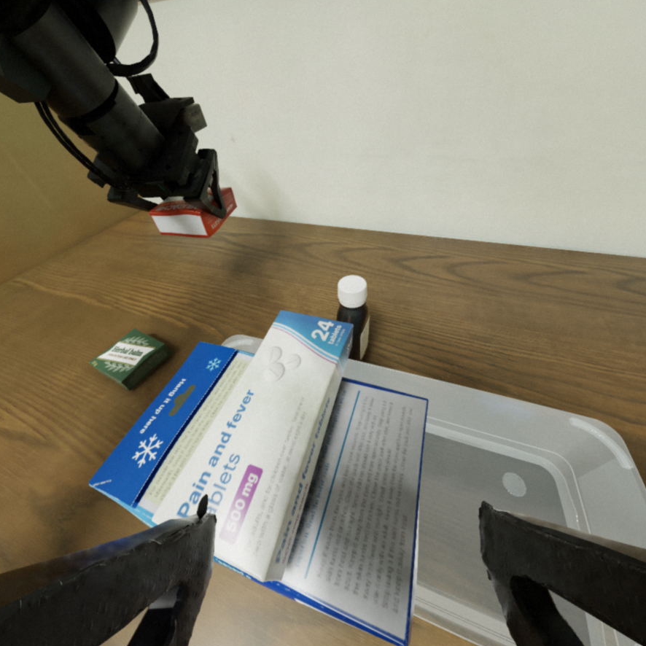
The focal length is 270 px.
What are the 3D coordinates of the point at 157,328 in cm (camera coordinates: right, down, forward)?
(-24.6, 0.5, 41.3)

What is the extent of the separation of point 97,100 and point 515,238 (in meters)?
0.60

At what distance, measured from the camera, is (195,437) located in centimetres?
16.2

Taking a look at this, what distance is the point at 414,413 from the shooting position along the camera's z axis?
15.4cm

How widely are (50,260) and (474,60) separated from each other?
857 mm

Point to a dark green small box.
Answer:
[126, 361]

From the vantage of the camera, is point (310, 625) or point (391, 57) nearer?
point (310, 625)

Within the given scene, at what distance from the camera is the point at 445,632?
18.4 cm

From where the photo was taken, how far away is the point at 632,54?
0.29 metres

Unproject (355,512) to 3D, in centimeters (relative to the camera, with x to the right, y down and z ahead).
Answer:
(1.6, 8.6, 12.7)

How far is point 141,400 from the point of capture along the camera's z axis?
330 millimetres

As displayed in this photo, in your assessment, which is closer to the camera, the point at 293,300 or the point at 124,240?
the point at 293,300

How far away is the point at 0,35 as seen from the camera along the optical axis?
16.9 centimetres

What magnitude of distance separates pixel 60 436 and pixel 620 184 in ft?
2.63

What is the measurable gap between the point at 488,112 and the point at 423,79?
4.18 inches

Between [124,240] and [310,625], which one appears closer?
[310,625]

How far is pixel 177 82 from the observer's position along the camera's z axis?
0.50 meters

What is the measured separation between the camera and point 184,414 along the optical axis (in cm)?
16.9
